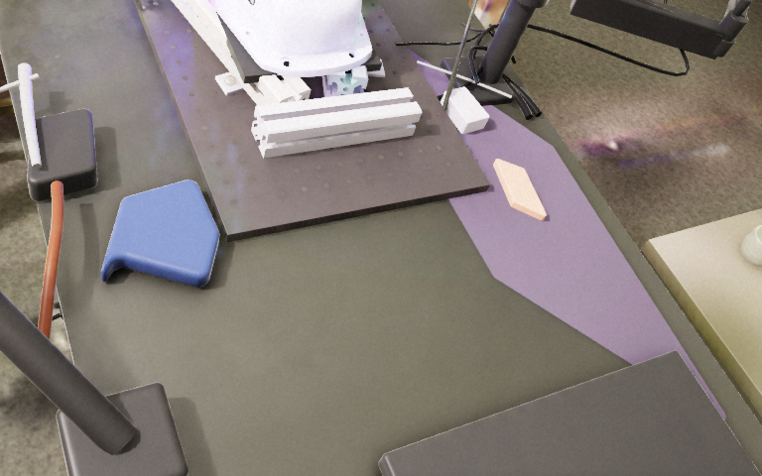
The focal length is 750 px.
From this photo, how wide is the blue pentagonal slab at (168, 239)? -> Around 9.4 cm across.
